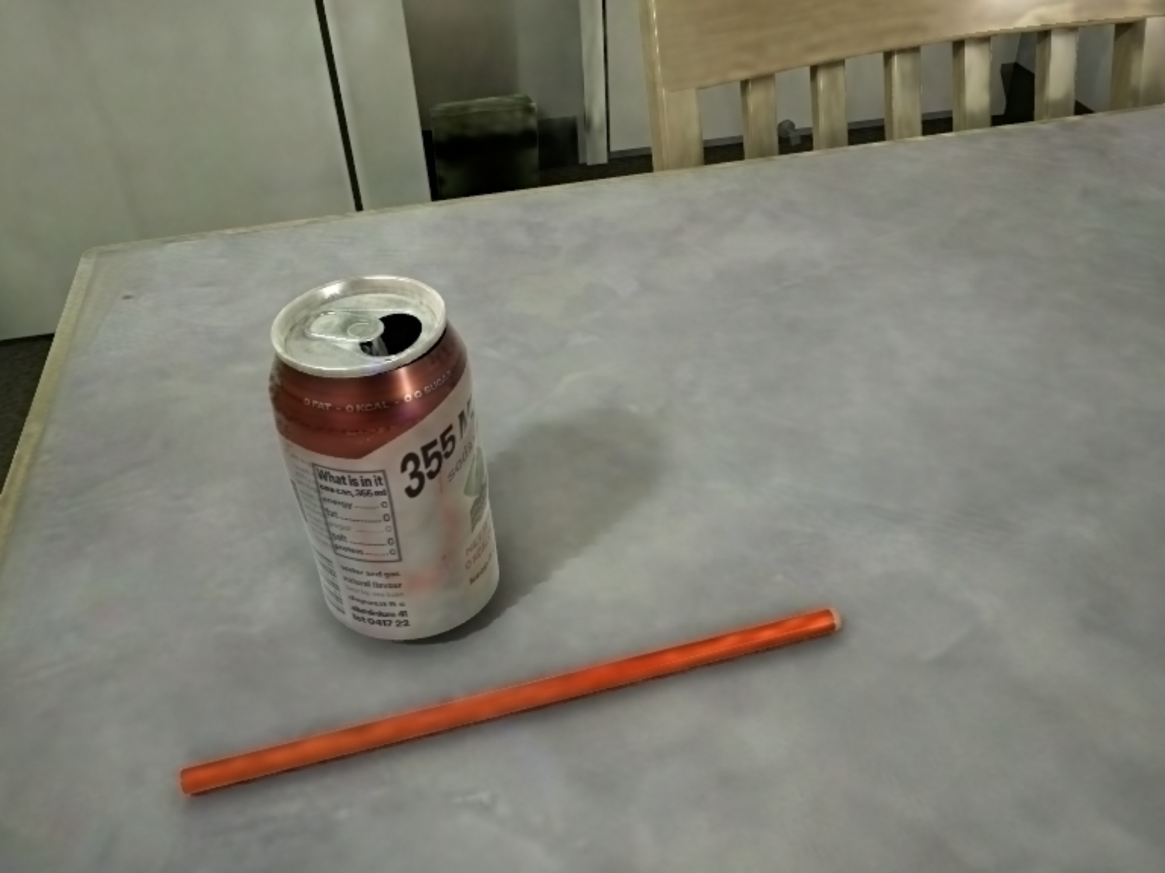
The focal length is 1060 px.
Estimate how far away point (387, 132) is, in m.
1.85
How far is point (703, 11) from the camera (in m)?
0.70
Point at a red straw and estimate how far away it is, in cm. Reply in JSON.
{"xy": [803, 629], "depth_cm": 37.8}
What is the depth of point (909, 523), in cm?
42.8
